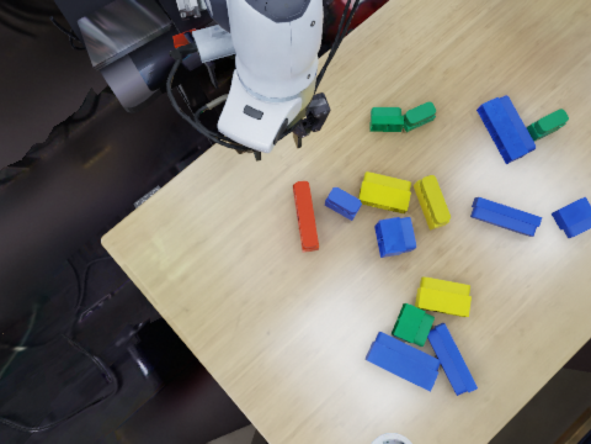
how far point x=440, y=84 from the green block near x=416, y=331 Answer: 500 millimetres
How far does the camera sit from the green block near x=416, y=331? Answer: 984 millimetres
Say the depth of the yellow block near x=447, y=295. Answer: 996 millimetres
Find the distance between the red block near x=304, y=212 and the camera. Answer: 996 millimetres
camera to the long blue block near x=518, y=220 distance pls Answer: 1024 millimetres
